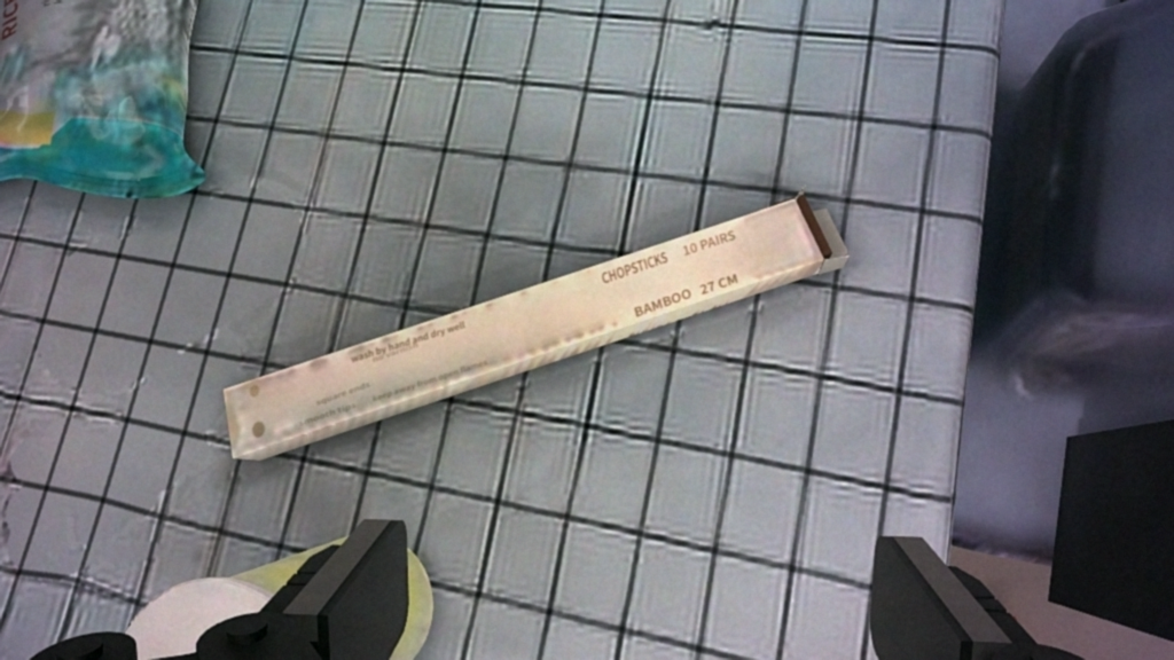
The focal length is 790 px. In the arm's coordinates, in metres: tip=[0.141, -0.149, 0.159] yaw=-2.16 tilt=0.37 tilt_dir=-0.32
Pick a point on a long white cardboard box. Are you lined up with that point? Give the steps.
Long white cardboard box: pixel (572, 307)
Going straight down, the gripper lands at: (686, 519)
Offset right in the image ≈ -0.058 m
Offset up in the image ≈ 0.104 m
Image right, in the arm's axes = (cos(yaw), sin(yaw)) = (cos(-2.16), sin(-2.16)) = (-0.556, -0.831)
Image up, in the arm's axes = (-sin(yaw), cos(yaw)) = (0.831, -0.556)
Move = offset right × image right + offset up × image up = -0.058 × (-0.556, -0.831) + 0.104 × (0.831, -0.556) = (0.119, -0.010) m
Target = tip + move = (0.141, -0.149) + (0.119, -0.010) = (0.260, -0.159) m
Distance to move = √(0.119² + (-0.010)²) = 0.119 m
Lined up (within 0.02 m)? 0.119 ≥ 0.02, so no
